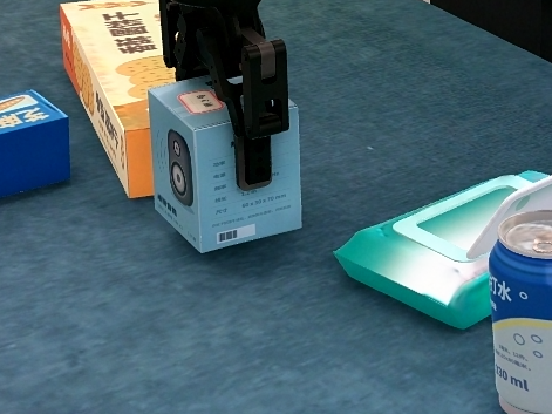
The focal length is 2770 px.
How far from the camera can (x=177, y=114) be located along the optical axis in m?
1.68

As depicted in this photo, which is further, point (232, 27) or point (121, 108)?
point (121, 108)

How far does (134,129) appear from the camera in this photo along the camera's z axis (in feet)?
5.86

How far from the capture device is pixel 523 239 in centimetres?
151.4

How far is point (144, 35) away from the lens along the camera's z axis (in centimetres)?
192.6

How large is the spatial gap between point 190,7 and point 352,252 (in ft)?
0.59

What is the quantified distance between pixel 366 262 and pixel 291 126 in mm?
96

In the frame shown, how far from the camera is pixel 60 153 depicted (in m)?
1.82

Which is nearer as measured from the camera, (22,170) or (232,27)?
(232,27)

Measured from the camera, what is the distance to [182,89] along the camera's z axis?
171.4 centimetres

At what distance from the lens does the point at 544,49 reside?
212.2cm

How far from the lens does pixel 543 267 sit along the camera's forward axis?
149.1 centimetres

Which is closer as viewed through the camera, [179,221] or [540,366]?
[540,366]

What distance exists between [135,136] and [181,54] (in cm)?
10.1

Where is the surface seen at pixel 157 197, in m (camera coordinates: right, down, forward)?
(-0.075, -0.006, 1.745)

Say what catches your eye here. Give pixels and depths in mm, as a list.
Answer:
- blue biscuit box (9,134): 1799 mm

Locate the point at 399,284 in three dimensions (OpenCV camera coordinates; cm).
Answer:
(7.3, 4.6, 164.9)

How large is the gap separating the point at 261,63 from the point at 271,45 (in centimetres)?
1.2
